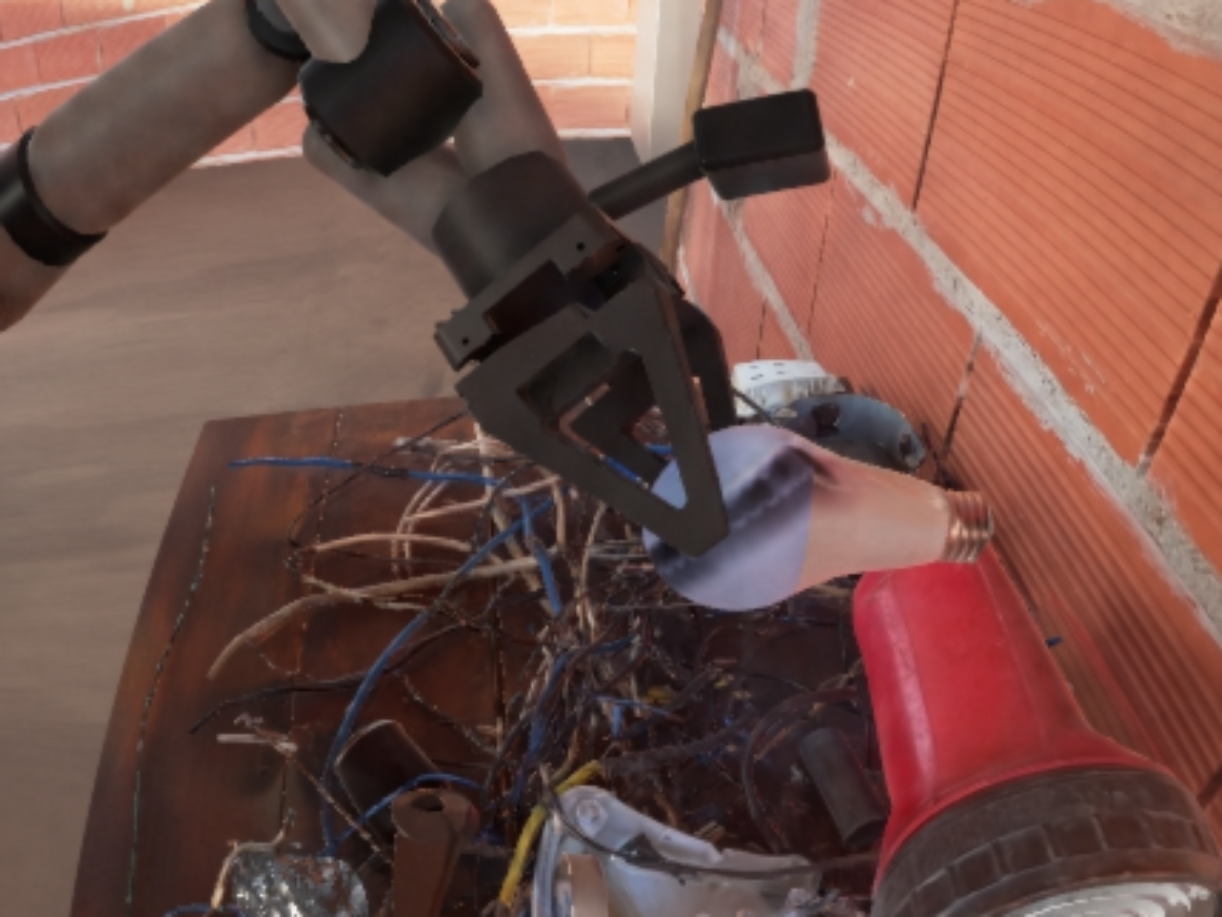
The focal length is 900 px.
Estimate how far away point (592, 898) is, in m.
0.31
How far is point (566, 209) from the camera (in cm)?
28.5
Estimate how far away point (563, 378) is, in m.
0.26
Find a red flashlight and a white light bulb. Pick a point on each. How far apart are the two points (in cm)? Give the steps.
Red flashlight: pixel (1017, 898), depth: about 23.0 cm
White light bulb: pixel (872, 515), depth: about 28.4 cm
Gap across the image: about 11.4 cm
Depth gap = 28.4 - 23.0 = 5.4 cm
Total distance = sqrt(gap across the image^2 + depth gap^2) = sqrt(11.4^2 + 5.4^2) = 12.6 cm
